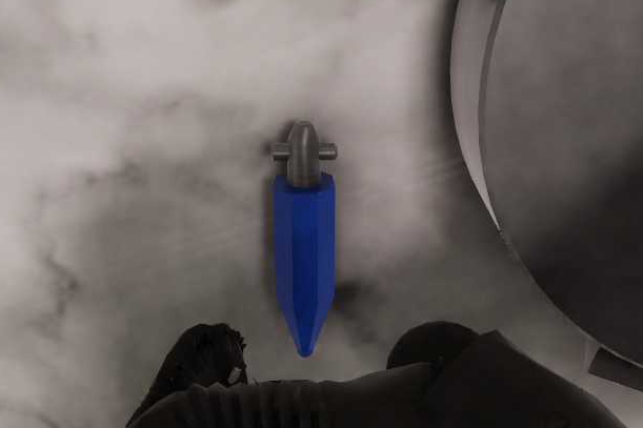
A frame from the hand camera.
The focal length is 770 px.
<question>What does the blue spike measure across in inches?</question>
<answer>0.5 inches</answer>
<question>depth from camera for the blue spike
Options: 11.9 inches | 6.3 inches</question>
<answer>6.3 inches</answer>
